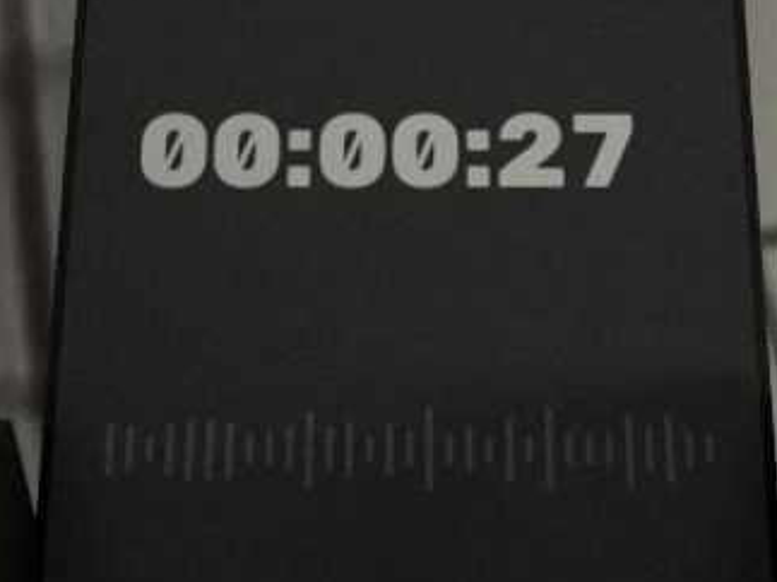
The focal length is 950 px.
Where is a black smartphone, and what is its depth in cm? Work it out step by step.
Pixel: (426, 222)
Endpoints: (52, 303), (764, 303)
Apparent size = 764 - 52 = 712 px
True size ≈ 7.3 cm
Depth = focal length * true size / apparent size = 950 * 7.3 / 712 = 9.7 cm
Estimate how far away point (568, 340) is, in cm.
9.7
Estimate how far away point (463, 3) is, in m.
0.104
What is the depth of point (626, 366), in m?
0.097
